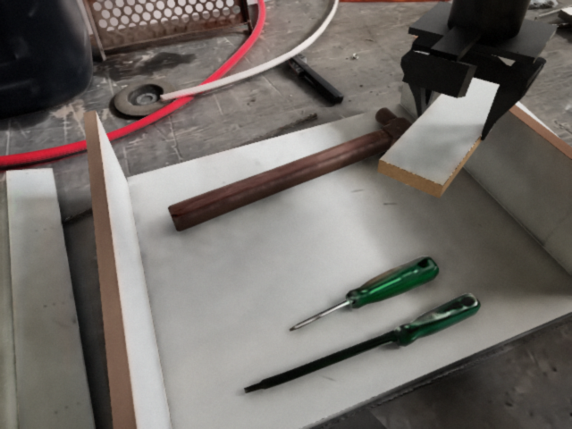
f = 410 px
The direct distance between the rusty barbecue grill @ (182,28) and the white hose @ (325,24) works out to 30.9 centimeters.
Of the two, the spot at (27,347) and the rusty barbecue grill @ (182,28), the farther is the rusty barbecue grill @ (182,28).
The estimated depth of the red hose @ (65,149) from the camera is 66.3 centimeters.
The vector from the long green screwdriver @ (469,302) to the red hose @ (65,149) has a length of 62.6 centimeters.
When the spot at (484,163) and the white hose @ (325,24) are compared by camera distance, the farther is the white hose @ (325,24).
The range from the camera to the long green screwdriver @ (469,302) is 42.9 centimeters.
In this photo, of the spot at (452,331) and the spot at (234,263), the more distant one is the spot at (234,263).
The spot at (458,248) lies at roughly 50.3 centimeters from the camera.
